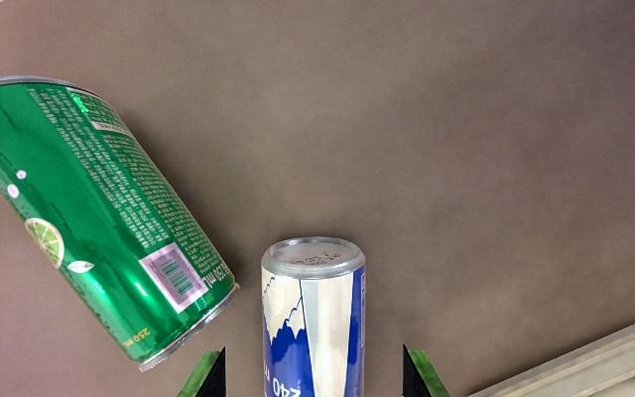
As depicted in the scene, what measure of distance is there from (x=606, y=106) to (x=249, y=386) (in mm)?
297

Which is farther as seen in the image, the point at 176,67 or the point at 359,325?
the point at 176,67

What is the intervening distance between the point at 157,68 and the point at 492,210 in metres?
0.233

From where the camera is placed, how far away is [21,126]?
0.252 ft

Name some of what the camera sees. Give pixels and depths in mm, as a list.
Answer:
- blue can [315,288]: 77 mm

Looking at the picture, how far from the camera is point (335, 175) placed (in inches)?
5.03

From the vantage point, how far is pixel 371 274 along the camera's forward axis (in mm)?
131

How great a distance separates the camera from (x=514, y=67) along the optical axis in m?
0.124

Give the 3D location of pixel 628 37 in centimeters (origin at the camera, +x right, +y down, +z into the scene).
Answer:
(19.4, -10.0, 12.3)

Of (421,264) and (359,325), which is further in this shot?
(421,264)

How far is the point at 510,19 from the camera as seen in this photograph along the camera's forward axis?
0.402 ft

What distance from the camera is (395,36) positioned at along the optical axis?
123 mm

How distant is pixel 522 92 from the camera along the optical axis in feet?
0.410

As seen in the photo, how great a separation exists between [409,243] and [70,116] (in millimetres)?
185

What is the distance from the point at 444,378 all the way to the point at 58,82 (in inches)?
10.72

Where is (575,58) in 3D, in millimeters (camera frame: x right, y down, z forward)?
(162, -88, 124)

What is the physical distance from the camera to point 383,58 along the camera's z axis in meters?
0.124
